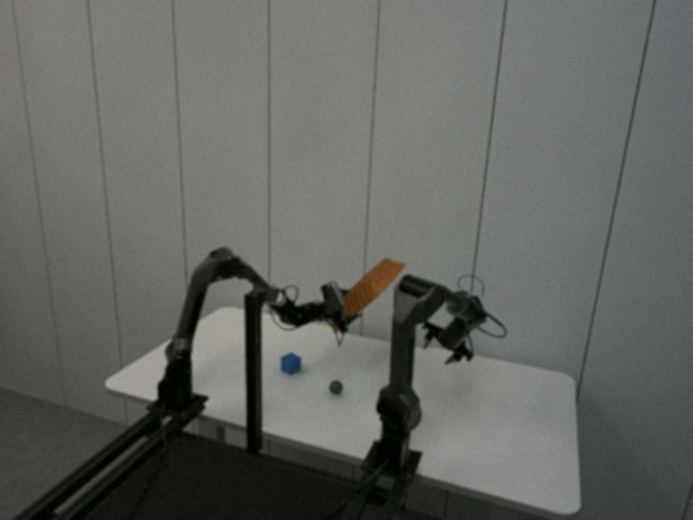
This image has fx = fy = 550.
the brown wicker basket located at (369, 291) camera range: 5.3 feet
the spot at (200, 222) z-depth: 7.3 feet
the spot at (690, 330) z distance from camera: 5.6 feet
distance camera to the spot at (126, 463): 4.1 feet
